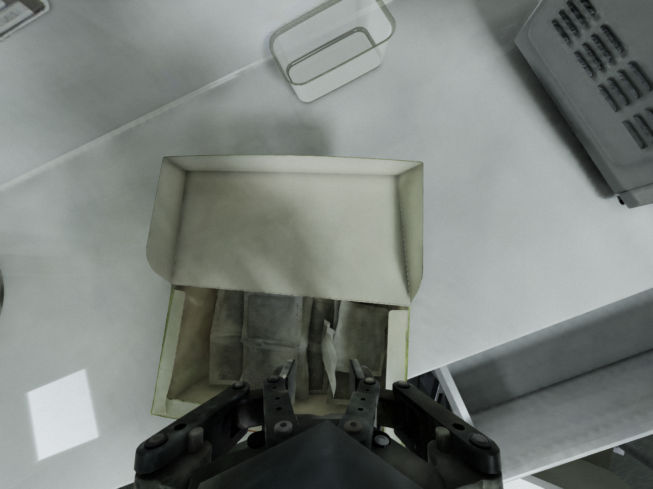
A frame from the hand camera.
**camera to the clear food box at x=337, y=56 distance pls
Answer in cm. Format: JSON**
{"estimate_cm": 39.6}

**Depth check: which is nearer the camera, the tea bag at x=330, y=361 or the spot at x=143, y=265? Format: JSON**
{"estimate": "tea bag at x=330, y=361"}

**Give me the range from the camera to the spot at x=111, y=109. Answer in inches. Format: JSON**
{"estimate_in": 15.5}

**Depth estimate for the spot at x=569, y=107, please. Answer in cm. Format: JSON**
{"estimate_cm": 31.1}

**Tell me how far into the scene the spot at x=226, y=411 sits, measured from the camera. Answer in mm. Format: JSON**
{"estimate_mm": 112}

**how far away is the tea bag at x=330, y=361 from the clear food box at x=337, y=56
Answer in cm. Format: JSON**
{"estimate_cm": 47.2}

